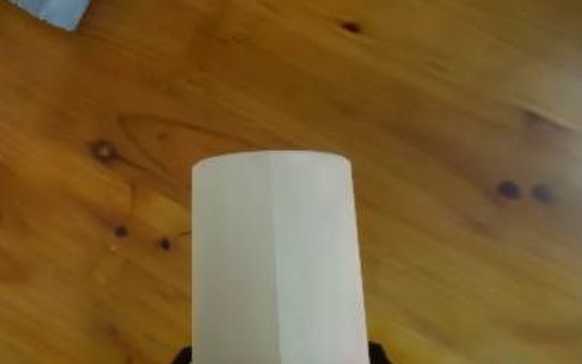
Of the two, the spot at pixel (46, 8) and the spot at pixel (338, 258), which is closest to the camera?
spot at pixel (338, 258)
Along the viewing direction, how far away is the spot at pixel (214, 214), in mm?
74
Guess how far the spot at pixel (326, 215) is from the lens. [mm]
74
